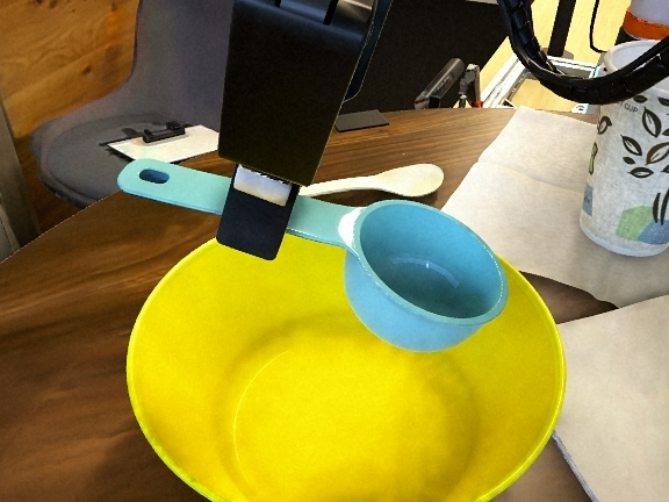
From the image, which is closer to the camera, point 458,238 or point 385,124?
point 458,238

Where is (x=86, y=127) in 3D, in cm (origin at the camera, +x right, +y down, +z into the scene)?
(-71.4, -35.6, 176.6)

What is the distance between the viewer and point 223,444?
0.275 m

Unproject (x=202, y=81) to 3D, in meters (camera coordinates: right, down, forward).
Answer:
(-0.413, -0.531, 1.918)

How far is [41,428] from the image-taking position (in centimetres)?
29.1

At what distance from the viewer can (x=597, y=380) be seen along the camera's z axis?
0.311 meters

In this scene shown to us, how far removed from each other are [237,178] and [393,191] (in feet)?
0.878

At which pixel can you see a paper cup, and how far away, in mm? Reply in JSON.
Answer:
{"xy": [633, 207], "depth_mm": 367}

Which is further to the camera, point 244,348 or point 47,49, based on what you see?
point 47,49

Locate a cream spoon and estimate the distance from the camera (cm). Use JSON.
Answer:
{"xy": [411, 185], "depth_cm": 45.6}

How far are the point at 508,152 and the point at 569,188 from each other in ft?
0.206

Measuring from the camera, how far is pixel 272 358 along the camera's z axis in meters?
0.318

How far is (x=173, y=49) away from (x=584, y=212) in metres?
1.784

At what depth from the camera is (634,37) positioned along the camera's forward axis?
78.9 centimetres

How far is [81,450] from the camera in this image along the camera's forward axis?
28.2cm

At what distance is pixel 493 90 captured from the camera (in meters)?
1.040

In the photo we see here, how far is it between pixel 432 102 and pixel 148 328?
83.0cm

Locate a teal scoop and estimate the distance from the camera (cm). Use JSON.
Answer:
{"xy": [434, 270], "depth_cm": 25.3}

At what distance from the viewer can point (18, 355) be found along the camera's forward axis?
327mm

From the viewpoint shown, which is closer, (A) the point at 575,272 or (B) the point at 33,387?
(B) the point at 33,387
